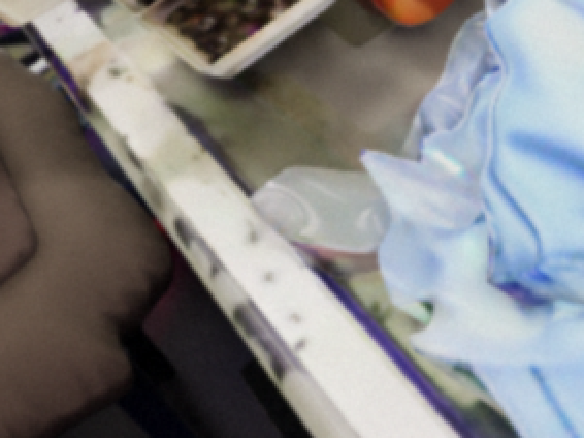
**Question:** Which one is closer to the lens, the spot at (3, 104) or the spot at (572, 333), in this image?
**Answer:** spot at (572, 333)

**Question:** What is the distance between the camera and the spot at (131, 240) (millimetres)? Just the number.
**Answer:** 937

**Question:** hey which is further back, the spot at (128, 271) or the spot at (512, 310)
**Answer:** spot at (128, 271)

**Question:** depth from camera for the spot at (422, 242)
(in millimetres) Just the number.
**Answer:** 668

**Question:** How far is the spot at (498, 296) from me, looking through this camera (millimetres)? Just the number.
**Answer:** 629

